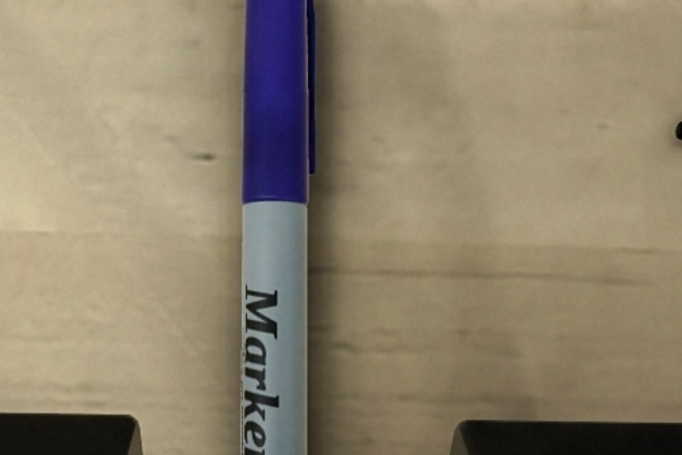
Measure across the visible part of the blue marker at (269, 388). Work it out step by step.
Physical size ~ 1.1 cm
Endpoints: (241, 388), (306, 388)
Size in the image = 306 - 241 = 65 px
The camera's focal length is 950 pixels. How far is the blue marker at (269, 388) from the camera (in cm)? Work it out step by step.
Depth = focal length * physical size / size in the image = 950 * 1.1 / 65 = 16.1 cm
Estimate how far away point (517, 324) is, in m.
0.17
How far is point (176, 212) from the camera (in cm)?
17.5
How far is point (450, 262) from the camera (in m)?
0.17
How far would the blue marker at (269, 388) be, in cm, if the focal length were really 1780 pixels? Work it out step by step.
Depth = focal length * physical size / size in the image = 1780 * 1.1 / 65 = 30.1 cm
